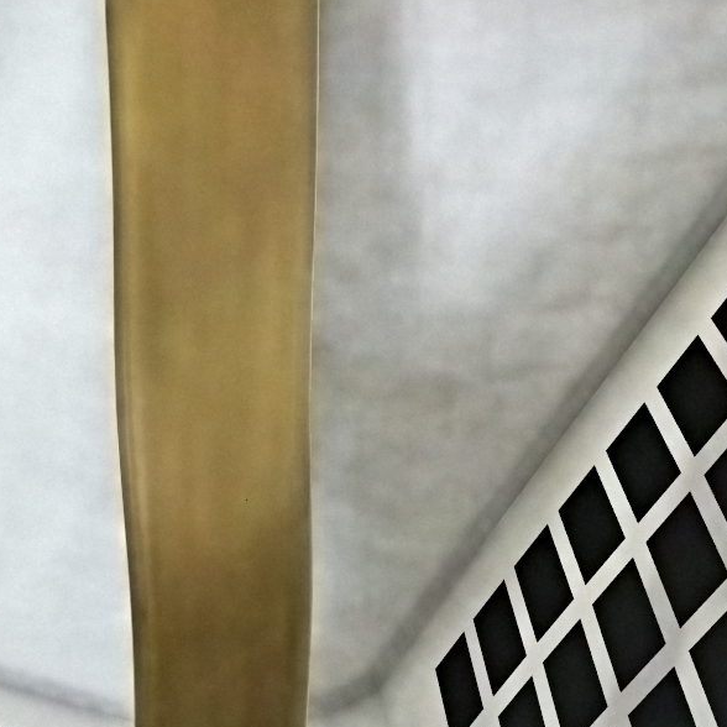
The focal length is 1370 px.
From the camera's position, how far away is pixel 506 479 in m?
0.242

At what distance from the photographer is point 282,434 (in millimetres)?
158

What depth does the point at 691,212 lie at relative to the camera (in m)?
0.212

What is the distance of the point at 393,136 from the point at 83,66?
0.046 metres

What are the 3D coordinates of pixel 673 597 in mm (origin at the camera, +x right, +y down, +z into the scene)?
(57, 43, 262)

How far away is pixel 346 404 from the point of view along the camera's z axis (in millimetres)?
228

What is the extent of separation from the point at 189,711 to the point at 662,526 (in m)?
0.116

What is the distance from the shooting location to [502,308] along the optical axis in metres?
0.219

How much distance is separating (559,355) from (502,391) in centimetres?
1.1

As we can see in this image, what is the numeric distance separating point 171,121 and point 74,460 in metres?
0.096

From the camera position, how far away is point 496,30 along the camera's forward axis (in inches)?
7.54

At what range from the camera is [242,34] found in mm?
150

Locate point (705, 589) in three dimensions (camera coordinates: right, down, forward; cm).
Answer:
(6.3, 4.2, 26.2)

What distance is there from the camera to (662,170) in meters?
0.206

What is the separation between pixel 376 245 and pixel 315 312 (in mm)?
15

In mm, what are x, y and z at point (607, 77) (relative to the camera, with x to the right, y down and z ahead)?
(35, -41, 197)

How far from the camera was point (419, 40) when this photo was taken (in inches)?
7.54
